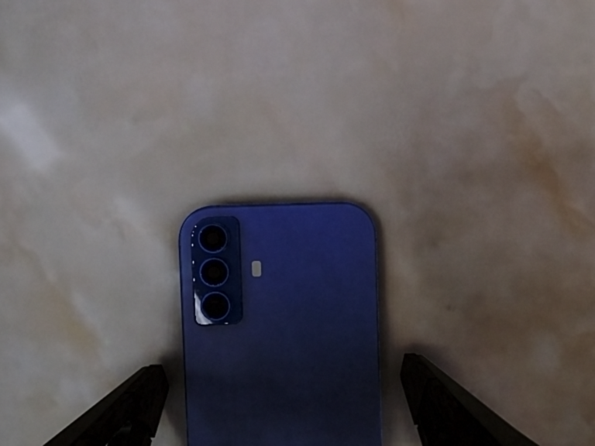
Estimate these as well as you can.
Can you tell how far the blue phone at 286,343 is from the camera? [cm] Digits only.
8.4
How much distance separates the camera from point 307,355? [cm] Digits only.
8.4
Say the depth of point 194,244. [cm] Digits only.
8.0
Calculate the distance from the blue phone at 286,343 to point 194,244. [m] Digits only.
0.048
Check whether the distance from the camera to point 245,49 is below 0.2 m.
yes
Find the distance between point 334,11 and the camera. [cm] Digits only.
9.1
